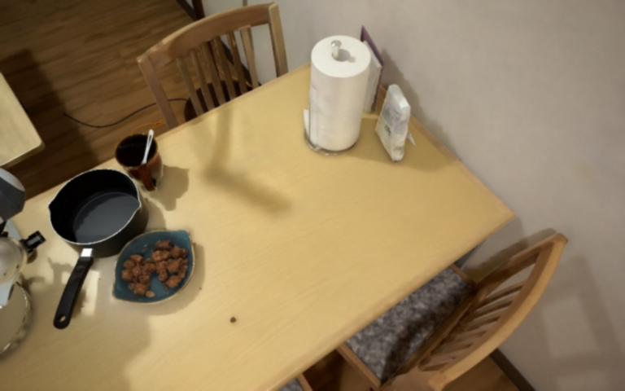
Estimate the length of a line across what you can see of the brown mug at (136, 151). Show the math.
Physical size ~ 13.6 cm
Edges: (124, 137), (160, 179)
Apparent size = sqrt((160 - 124)**2 + (179 - 137)**2) = 55 px
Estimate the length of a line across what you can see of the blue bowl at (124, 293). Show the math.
Physical size ~ 18.6 cm
Edges: (113, 267), (194, 267)
Apparent size = 194 - 113 = 81 px
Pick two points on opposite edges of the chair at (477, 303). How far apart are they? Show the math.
Physical size ~ 65.3 cm
Edges: (368, 384), (567, 238)
Apparent size = sqrt((567 - 368)**2 + (384 - 238)**2) = 247 px
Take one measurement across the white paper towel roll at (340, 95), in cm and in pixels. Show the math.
Physical size ~ 30.0 cm
Edges: (340, 35), (340, 149)
Apparent size = 149 - 35 = 114 px
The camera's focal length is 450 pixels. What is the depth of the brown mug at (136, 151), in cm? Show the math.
Depth = focal length * physical size / apparent size = 450 * 13.6 / 55 = 111.3 cm
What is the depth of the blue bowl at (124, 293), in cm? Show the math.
Depth = focal length * physical size / apparent size = 450 * 18.6 / 81 = 103.3 cm
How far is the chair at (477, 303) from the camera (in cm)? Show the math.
Depth = focal length * physical size / apparent size = 450 * 65.3 / 247 = 119.0 cm
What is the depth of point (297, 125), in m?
1.30
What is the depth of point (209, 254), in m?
1.09
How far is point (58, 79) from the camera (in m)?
2.44
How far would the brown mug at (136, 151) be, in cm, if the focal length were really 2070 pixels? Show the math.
Depth = focal length * physical size / apparent size = 2070 * 13.6 / 55 = 511.9 cm
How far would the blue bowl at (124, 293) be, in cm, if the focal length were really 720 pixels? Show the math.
Depth = focal length * physical size / apparent size = 720 * 18.6 / 81 = 165.3 cm
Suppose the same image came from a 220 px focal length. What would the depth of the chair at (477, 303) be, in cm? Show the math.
Depth = focal length * physical size / apparent size = 220 * 65.3 / 247 = 58.2 cm
